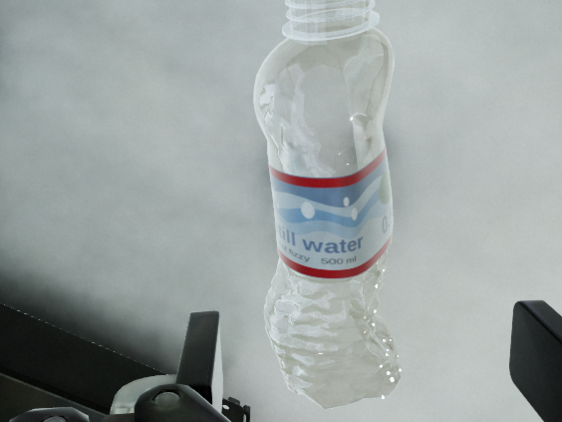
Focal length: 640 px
How far does the camera sit from the empty plastic bottle at [317, 313]? Write numbers in words.
Answer:
Two hundred twenty-seven millimetres
Which of these is closer to the viewer: the spot at pixel [487, 96] or the spot at pixel [545, 336]?
Answer:
The spot at pixel [545, 336]
How long would a straight line from the spot at pixel [92, 387] to the empty plastic bottle at [317, 313] be? Write numbers in words.
Answer:
Ninety-three millimetres
Of the two, the spot at pixel [163, 220] and the spot at pixel [407, 378], which one is farther back?
Answer:
The spot at pixel [407, 378]
